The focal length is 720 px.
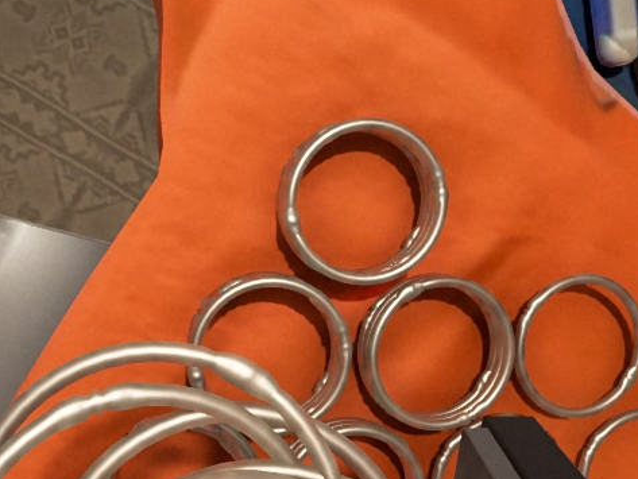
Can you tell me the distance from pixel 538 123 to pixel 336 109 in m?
0.058

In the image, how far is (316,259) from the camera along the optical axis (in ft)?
0.511

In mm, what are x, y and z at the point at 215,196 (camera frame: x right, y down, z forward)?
(-24, -10, 163)

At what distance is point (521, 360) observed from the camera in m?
0.182

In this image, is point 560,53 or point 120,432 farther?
point 560,53

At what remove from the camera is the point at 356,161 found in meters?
0.168

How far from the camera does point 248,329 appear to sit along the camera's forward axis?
16.6cm

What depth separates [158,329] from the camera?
0.526 ft

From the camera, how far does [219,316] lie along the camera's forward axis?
0.536 ft

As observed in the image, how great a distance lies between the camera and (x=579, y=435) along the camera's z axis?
0.194 metres

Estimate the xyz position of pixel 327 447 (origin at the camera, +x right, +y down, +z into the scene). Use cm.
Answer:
(0.1, 2.8, 9.9)

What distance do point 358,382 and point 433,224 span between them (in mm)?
42

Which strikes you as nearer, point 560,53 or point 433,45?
point 433,45

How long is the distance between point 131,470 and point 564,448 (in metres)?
0.109

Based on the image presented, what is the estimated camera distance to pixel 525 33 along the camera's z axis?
20.2cm

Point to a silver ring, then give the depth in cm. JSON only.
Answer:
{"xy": [331, 401], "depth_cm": 15.8}

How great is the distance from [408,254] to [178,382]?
0.194 ft
